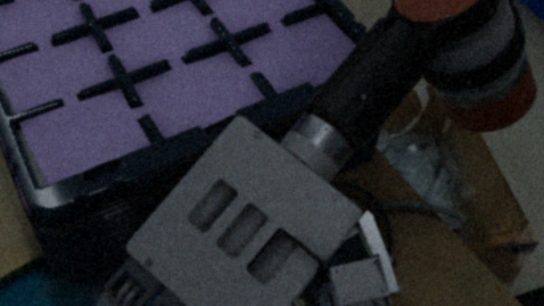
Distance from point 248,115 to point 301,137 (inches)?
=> 6.1
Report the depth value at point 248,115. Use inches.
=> 23.4
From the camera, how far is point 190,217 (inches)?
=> 17.3
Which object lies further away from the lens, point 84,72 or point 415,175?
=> point 415,175
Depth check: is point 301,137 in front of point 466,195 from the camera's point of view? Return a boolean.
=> True
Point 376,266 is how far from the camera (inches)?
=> 16.4
